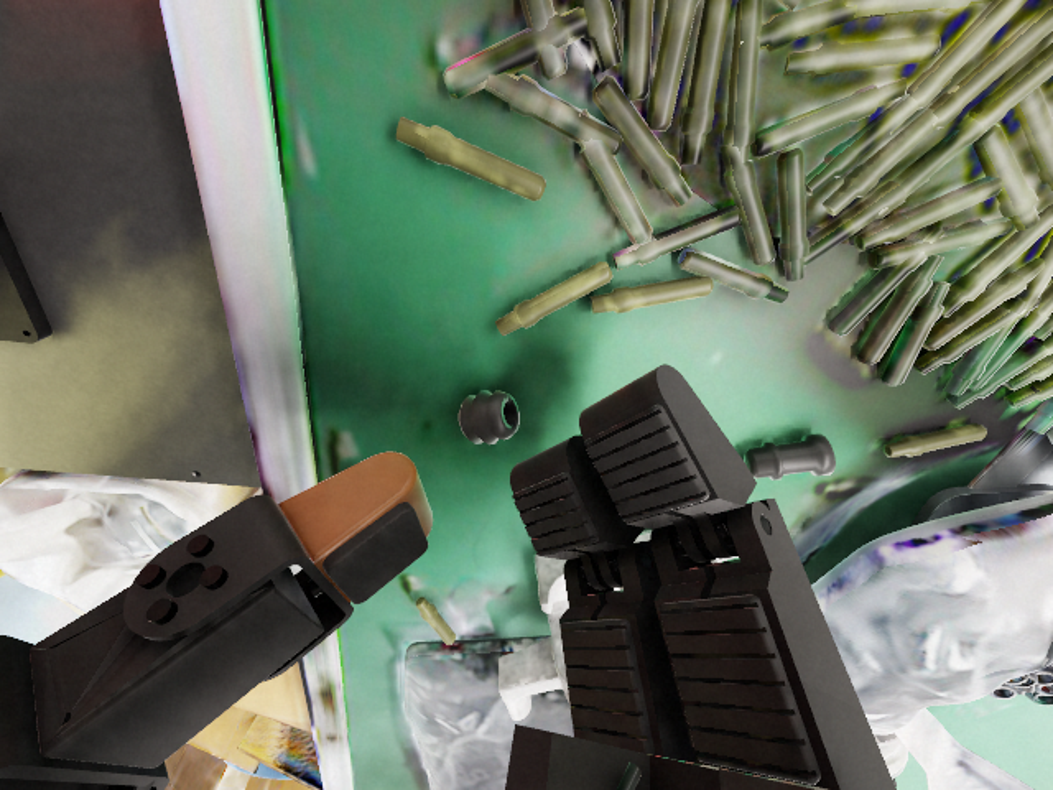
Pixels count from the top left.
- the ribbed rubber bushing at (496, 423) breadth (inches): 0.7
- the olive pin at (644, 298) range from camera (inches): 4.3
- estimated depth of the ribbed rubber bushing at (496, 423) (inches): 4.6
